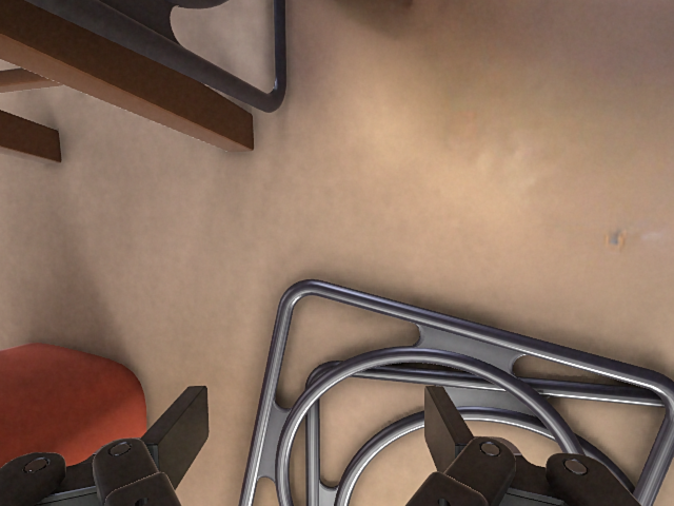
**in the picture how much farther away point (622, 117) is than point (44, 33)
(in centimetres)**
Point (622, 117) is more remote from the camera than point (44, 33) by 9.9 centimetres.

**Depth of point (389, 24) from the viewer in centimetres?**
Point (389, 24) appears at a camera distance of 28.4 centimetres.

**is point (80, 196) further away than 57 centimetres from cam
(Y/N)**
N

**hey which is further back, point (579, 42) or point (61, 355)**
Between point (61, 355) and point (579, 42), the one that lies farther from the camera is point (61, 355).

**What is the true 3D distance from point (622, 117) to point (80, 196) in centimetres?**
The segment joining point (622, 117) and point (80, 196) has a length of 47.6 centimetres.

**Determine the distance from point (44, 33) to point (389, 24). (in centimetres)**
Going straight from point (44, 33) to point (389, 24) covers 22.7 centimetres.

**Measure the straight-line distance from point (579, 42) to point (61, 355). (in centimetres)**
Point (579, 42) and point (61, 355) are 53.4 centimetres apart.

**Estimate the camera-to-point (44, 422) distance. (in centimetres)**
From the viewpoint of this photo, point (44, 422) is 27.7 centimetres away.

